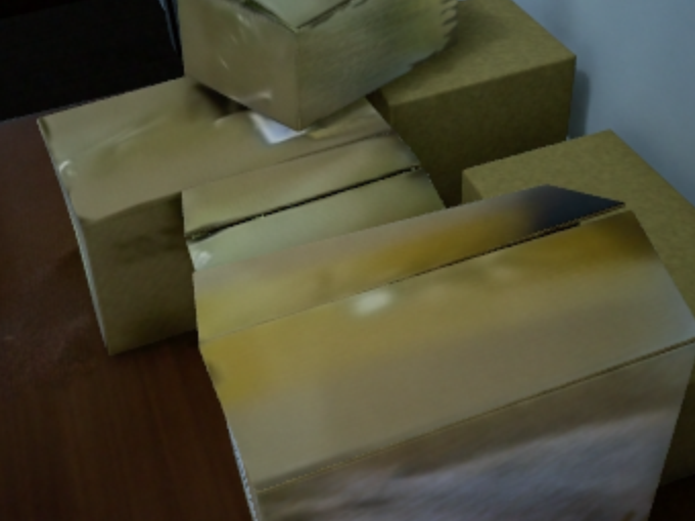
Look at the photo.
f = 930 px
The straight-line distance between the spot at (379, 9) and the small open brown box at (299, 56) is 51 mm.
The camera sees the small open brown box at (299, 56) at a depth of 417 mm.
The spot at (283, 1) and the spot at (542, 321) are 205 mm apart.
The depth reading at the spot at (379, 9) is 439 mm.
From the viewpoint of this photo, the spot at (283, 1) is 417 mm away.
